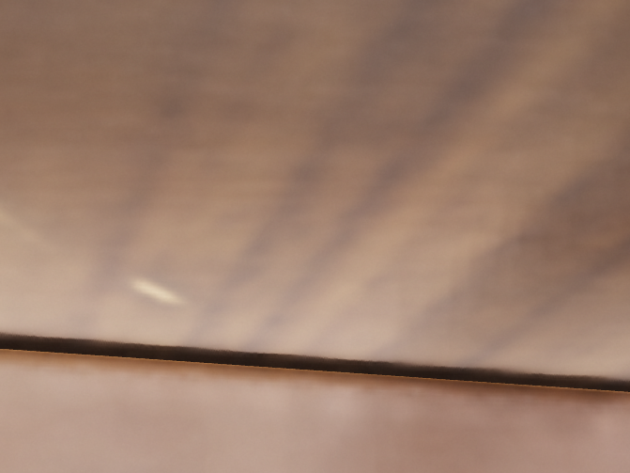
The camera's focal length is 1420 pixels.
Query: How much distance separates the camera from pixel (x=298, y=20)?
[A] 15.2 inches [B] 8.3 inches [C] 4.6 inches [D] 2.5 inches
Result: [D] 2.5 inches
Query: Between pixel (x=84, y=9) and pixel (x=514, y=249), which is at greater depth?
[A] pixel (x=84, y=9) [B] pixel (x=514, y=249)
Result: [B] pixel (x=514, y=249)
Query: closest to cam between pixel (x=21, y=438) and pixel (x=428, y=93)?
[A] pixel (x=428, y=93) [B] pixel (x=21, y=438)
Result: [A] pixel (x=428, y=93)
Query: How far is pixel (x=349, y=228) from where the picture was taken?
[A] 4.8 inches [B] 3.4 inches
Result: [B] 3.4 inches
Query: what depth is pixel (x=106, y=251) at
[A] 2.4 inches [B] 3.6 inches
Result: [B] 3.6 inches
